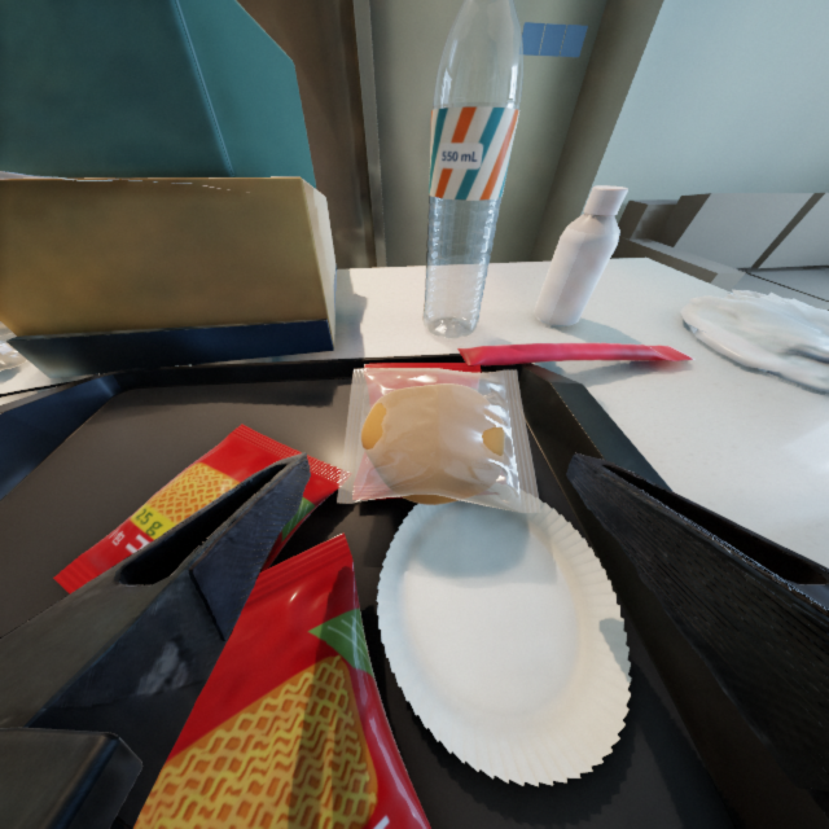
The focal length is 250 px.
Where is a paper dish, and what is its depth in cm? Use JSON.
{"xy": [482, 640], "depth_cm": 11.3}
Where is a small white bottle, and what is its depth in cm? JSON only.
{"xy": [582, 257], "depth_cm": 26.0}
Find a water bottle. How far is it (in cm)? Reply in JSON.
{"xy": [477, 184], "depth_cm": 19.5}
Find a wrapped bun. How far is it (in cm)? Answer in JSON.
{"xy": [478, 434], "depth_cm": 12.3}
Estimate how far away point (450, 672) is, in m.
0.11
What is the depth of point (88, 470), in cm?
17.0
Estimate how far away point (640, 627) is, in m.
0.12
